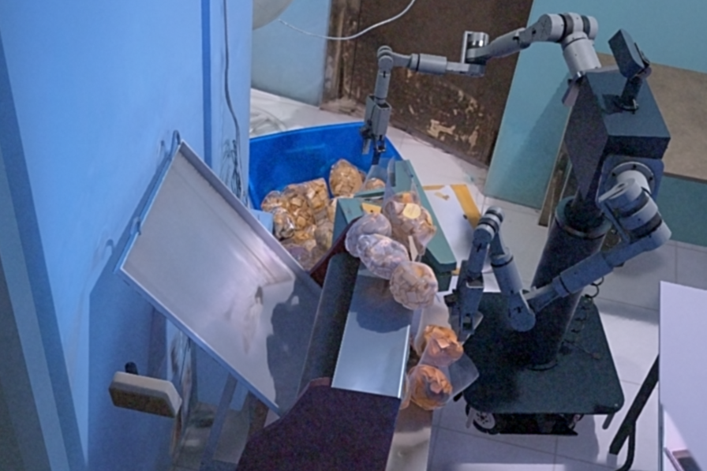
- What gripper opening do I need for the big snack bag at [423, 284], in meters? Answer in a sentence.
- A gripper closing on the big snack bag at [423, 284] needs an opening of about 0.11 m.
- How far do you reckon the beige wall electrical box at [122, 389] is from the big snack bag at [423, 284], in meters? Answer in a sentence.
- The beige wall electrical box at [122, 389] and the big snack bag at [423, 284] are 0.71 m apart.
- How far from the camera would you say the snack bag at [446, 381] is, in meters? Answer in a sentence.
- In this image, the depth of the snack bag at [446, 381] is roughly 2.52 m.
